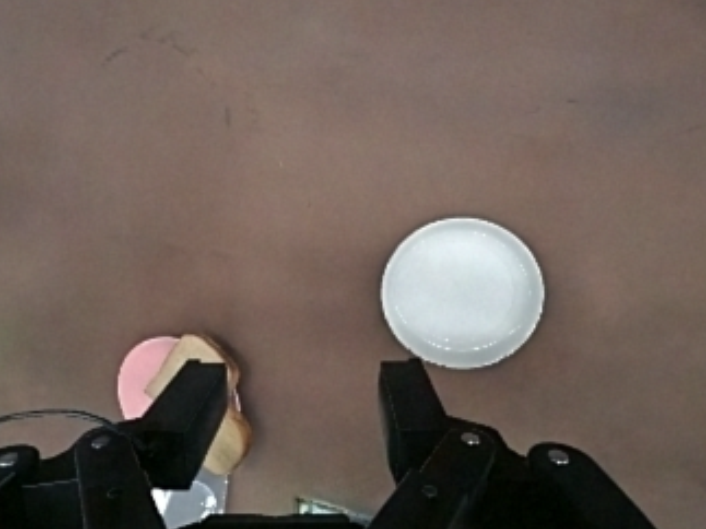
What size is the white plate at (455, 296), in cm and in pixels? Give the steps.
True size ≈ 18.5 cm
Opposite edges: (382, 292), (543, 292)
Size in pixels = 543 - 382 = 161 px
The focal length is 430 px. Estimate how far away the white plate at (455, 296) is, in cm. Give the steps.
Depth = focal length · true size / size in pixels = 430 · 18.5 / 161 = 49.4 cm
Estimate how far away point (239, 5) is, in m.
0.516
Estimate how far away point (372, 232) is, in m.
0.536
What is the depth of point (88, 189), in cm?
62.3
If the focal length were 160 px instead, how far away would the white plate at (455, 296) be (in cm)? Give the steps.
Depth = focal length · true size / size in pixels = 160 · 18.5 / 161 = 18.4 cm
